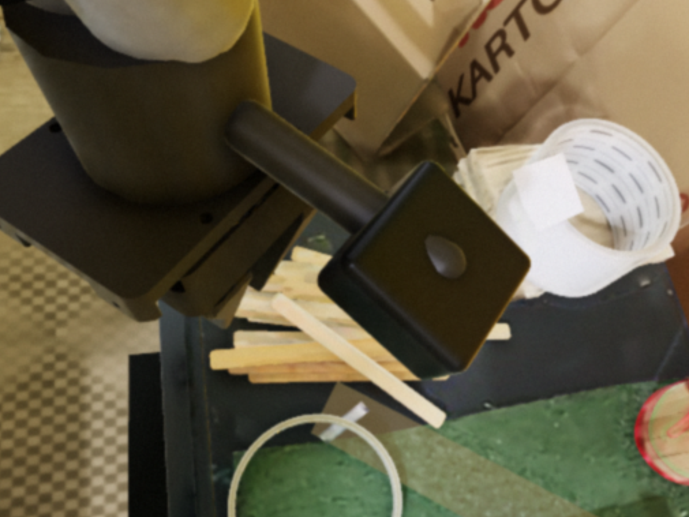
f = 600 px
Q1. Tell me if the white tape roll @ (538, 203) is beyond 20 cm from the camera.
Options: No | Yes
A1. Yes

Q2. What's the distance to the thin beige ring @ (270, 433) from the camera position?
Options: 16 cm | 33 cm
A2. 33 cm

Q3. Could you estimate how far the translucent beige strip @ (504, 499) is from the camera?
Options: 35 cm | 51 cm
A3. 35 cm

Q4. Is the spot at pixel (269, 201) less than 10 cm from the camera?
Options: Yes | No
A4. No

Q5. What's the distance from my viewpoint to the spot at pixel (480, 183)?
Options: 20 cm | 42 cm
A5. 42 cm

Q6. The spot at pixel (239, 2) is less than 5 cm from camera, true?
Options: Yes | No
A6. No

